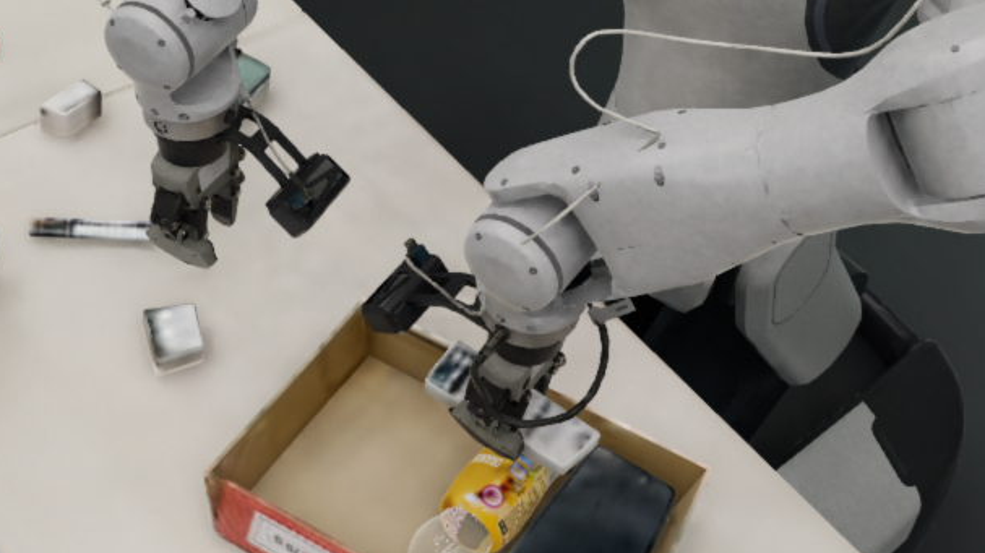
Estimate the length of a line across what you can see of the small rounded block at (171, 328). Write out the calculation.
Actual span: about 5.7 cm
Endpoints: (167, 306), (180, 369)
Span in the image = sqrt((180 - 167)^2 + (369 - 306)^2) = 64 px
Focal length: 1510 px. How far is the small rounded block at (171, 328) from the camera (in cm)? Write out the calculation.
Distance = focal length * actual span / span in the image = 1510 * 5.7 / 64 = 134.5 cm
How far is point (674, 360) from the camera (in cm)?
194.8
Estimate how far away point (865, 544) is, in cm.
183.2
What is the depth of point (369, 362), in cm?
135.5
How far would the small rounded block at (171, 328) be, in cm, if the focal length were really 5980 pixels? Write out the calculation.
Distance = focal length * actual span / span in the image = 5980 * 5.7 / 64 = 532.6 cm
